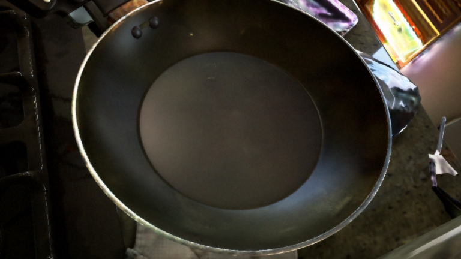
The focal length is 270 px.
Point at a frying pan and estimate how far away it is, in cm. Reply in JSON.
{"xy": [245, 89], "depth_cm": 22.2}
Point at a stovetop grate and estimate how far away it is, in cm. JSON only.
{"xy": [39, 173], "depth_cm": 30.1}
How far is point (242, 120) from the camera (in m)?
0.21
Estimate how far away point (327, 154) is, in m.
0.20
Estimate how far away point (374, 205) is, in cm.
41.3
